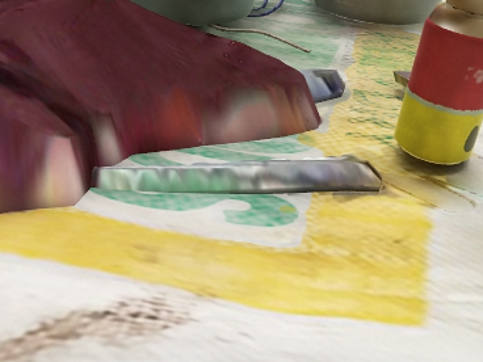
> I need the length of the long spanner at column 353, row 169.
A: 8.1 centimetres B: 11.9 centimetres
B
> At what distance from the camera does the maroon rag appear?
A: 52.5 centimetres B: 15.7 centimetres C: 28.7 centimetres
C
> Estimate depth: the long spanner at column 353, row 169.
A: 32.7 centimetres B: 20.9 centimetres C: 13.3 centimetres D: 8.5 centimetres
A
